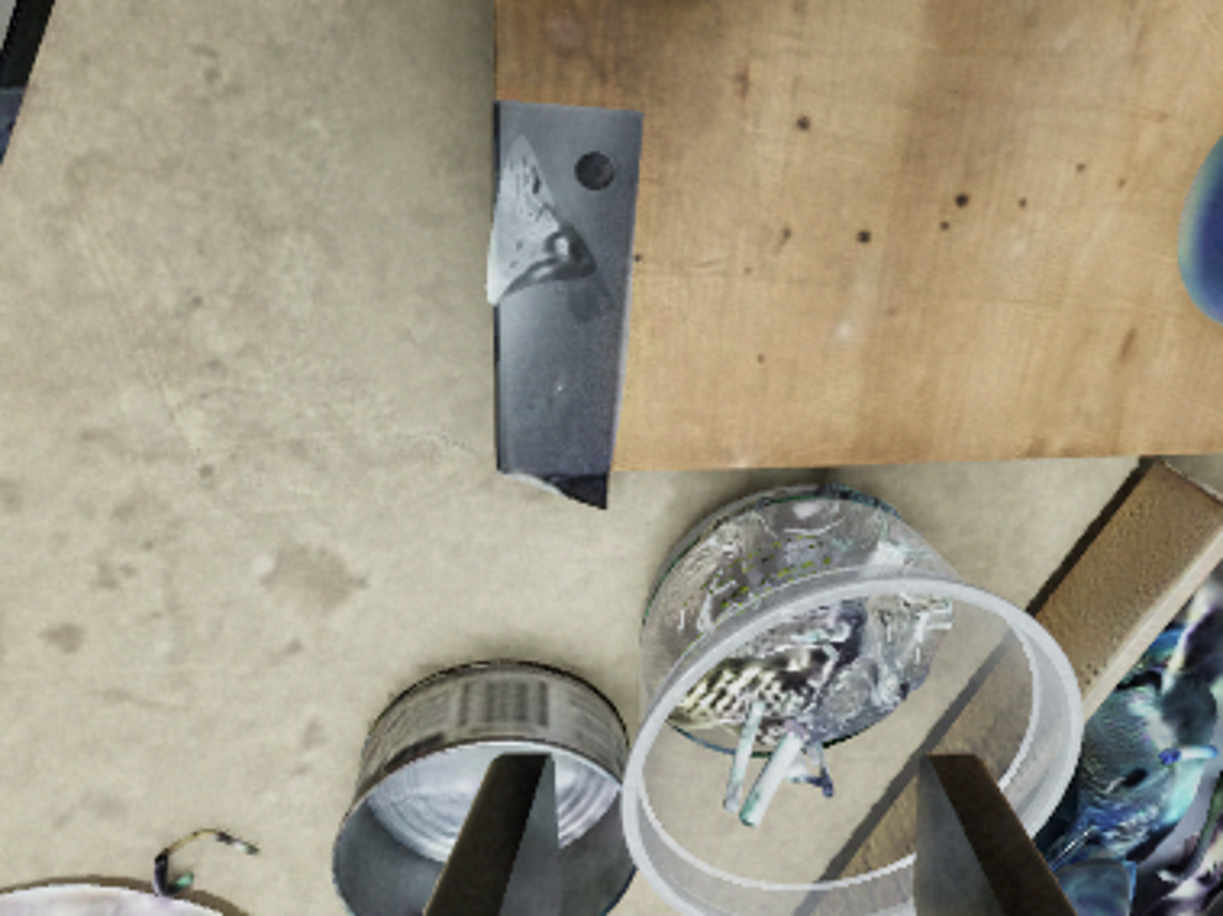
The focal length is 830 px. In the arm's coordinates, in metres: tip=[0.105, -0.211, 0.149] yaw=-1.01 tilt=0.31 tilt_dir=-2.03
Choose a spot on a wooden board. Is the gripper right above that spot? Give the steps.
Wooden board: at (1005, 117)
Where the gripper would land: (632, 405)
Error right in the image ~ 0.090 m
Error up in the image ~ 0.068 m
Image right, in the arm's axes = (cos(yaw), sin(yaw)) = (cos(-1.01), sin(-1.01)) = (0.532, -0.847)
Image up, in the arm's axes = (-sin(yaw), cos(yaw)) = (0.847, 0.532)
Move = error right * image right + error up * image up = 0.090 * (0.532, -0.847) + 0.068 * (0.847, 0.532) = (0.105, -0.040) m
Target = tip + move = (0.105, -0.211) + (0.105, -0.040) = (0.210, -0.251) m
Length of the move = sqrt(0.105**2 + (-0.040)**2) = 0.112 m
Lined up (within 0.02 m)? 0.112 >= 0.02, so no
